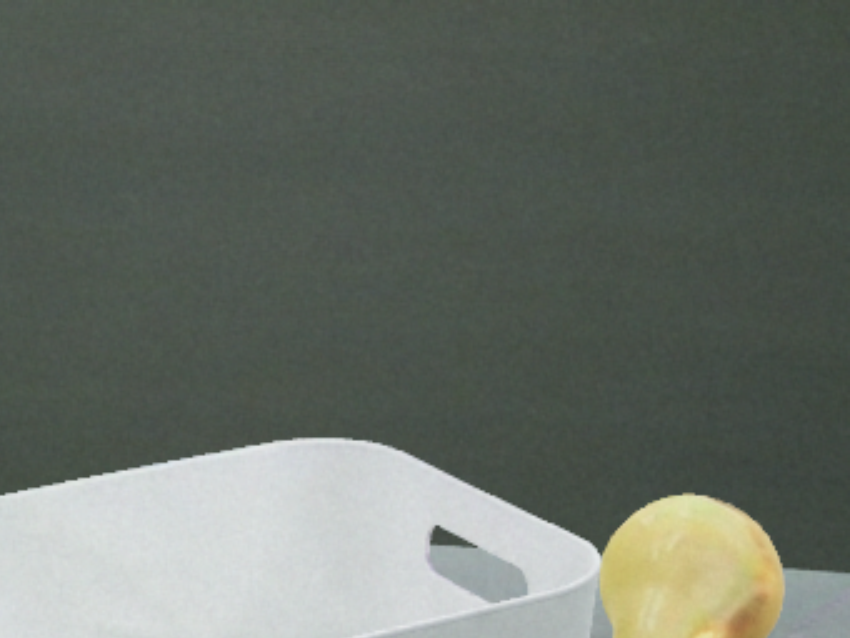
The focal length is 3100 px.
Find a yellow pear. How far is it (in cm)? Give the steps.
Pixel: (671, 584)
Edge pixels: (607, 612), (777, 556)
Apparent size = √((777 − 607)² + (612 − 556)²) = 179 px
Physical size ≈ 7.2 cm
Depth = focal length × physical size / apparent size = 3100 × 7.2 / 179 = 124.7 cm
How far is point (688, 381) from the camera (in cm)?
210.0
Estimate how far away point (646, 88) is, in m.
2.04
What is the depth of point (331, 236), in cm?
212.0
